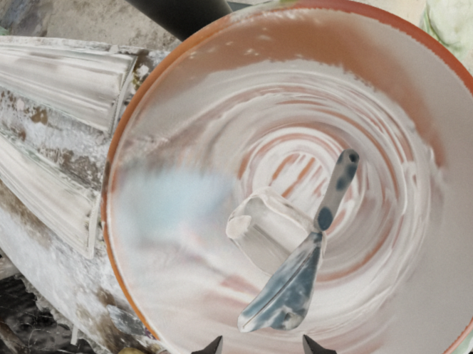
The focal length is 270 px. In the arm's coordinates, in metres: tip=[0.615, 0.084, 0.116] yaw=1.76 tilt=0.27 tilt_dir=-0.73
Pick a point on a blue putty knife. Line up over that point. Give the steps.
Blue putty knife: pixel (295, 285)
Going straight down, the gripper lands at: (275, 298)
Gap right in the image ≈ 0.015 m
Gap up in the image ≈ 0.007 m
Image right, in the arm's axes = (cos(yaw), sin(yaw)) = (cos(1.76), sin(1.76)) = (-0.188, 0.982)
Image up, in the arm's axes = (-sin(yaw), cos(yaw)) = (-0.982, -0.188)
Move = gap right × image right + gap up × image up = 0.015 × (-0.188, 0.982) + 0.007 × (-0.982, -0.188) = (-0.010, 0.013) m
Target = tip + move = (0.615, 0.084) + (-0.010, 0.013) = (0.605, 0.097) m
Distance to move = √((-0.010)² + 0.013²) = 0.016 m
Lined up to begin with (within 0.02 m)? 0.016 < 0.02, so yes
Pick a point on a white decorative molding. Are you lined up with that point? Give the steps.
White decorative molding: pixel (96, 84)
Going straight down, the gripper lands at: (275, 298)
Gap right in the image ≈ -0.289 m
Gap up in the image ≈ 0.225 m
Image right, in the arm's axes = (cos(yaw), sin(yaw)) = (cos(1.76), sin(1.76)) = (-0.188, 0.982)
Image up, in the arm's axes = (-sin(yaw), cos(yaw)) = (-0.982, -0.188)
Move = gap right × image right + gap up × image up = -0.289 × (-0.188, 0.982) + 0.225 × (-0.982, -0.188) = (-0.167, -0.326) m
Target = tip + move = (0.615, 0.084) + (-0.167, -0.326) = (0.448, -0.242) m
Distance to move = √((-0.167)² + (-0.326)²) = 0.366 m
Lined up (within 0.02 m)? 0.366 ≥ 0.02, so no
